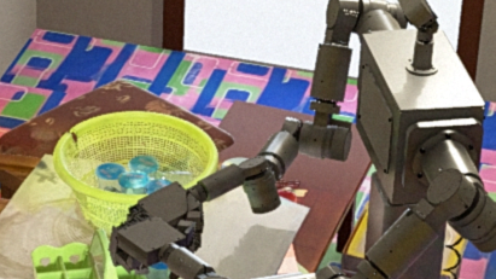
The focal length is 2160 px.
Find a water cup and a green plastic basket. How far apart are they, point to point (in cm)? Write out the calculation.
Water cup: at (111, 176), depth ≈ 484.5 cm
Green plastic basket: at (211, 166), depth ≈ 473.3 cm
Difference across the image ≈ 22.4 cm
Depth difference = 484.5 - 473.3 = 11.2 cm
Distance = sqrt(difference across the image^2 + depth difference^2) = sqrt(22.4^2 + 11.2^2) = 25.0 cm
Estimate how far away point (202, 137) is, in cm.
483.1
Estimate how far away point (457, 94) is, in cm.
432.1
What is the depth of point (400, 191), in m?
4.37
